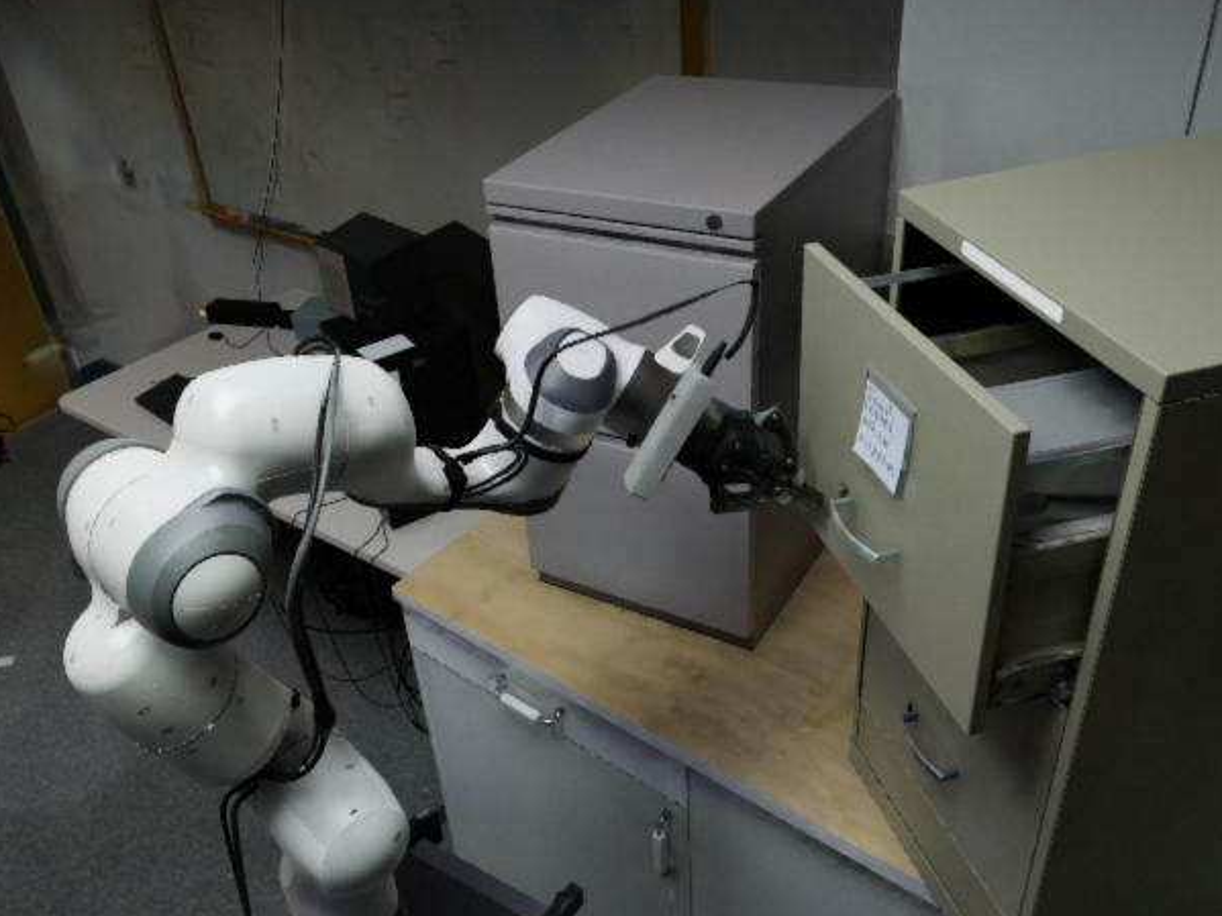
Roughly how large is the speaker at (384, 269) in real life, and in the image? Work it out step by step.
Real size: about 21.5 cm
Opposite edges: (324, 283), (427, 260)
Size in the image = sqrt((427 - 324)^2 + (283 - 260)^2) = 106 px
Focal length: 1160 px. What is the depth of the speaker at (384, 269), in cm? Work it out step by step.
Distance from the camera = focal length * real size / size in the image = 1160 * 21.5 / 106 = 235.3 cm
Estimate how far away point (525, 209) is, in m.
1.49
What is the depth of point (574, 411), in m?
1.05
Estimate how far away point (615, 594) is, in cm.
179.5
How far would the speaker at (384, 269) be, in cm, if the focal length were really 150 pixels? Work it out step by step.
Distance from the camera = focal length * real size / size in the image = 150 * 21.5 / 106 = 30.4 cm
